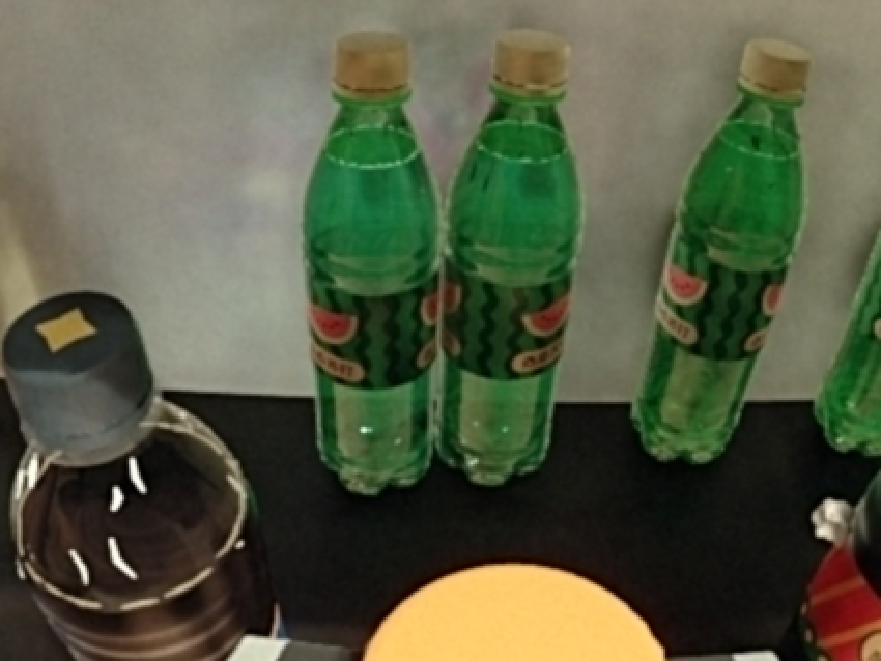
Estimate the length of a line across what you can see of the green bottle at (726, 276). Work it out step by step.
Real span ≈ 6.0 cm
Opposite edges: (665, 261), (783, 291)
Span in pixels = sqrt((783 - 665)^2 + (291 - 261)^2) = 122 px
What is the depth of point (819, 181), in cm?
40.6
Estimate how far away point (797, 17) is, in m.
0.354
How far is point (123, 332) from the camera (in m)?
0.143
